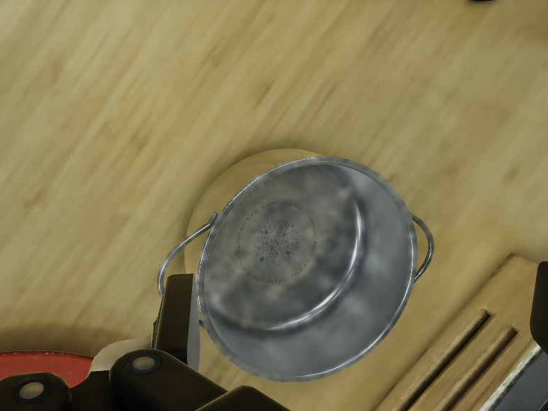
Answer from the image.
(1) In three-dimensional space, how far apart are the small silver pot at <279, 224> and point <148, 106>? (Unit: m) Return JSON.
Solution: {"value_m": 0.101}
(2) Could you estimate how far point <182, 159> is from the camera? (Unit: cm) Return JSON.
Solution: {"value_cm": 33.6}
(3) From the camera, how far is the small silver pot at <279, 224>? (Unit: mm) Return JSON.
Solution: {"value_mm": 363}
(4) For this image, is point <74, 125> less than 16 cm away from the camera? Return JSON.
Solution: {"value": false}
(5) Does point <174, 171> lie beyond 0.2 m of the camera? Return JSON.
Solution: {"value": true}
